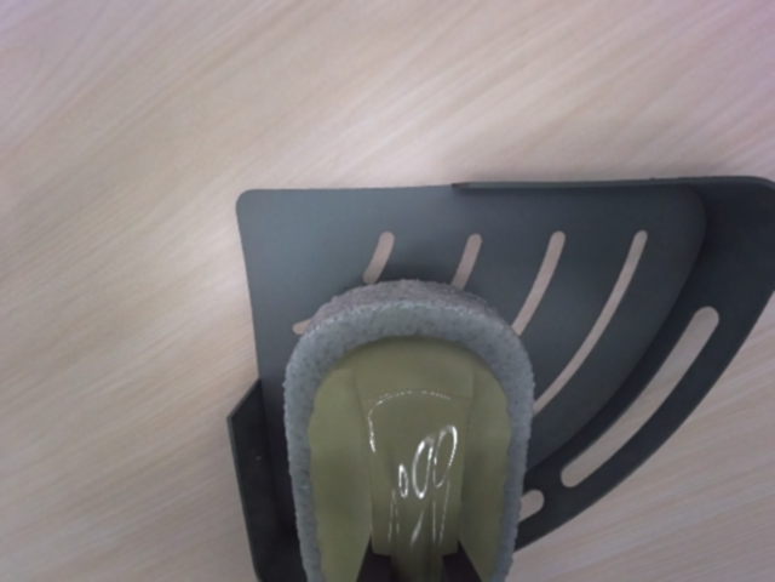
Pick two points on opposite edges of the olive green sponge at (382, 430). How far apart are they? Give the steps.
Physical size ≈ 7.6 cm
Edge pixels: (285, 430), (531, 430)
Apparent size = 531 - 285 = 246 px
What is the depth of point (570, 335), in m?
0.170
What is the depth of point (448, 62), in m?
0.135
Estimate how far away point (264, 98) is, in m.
0.140
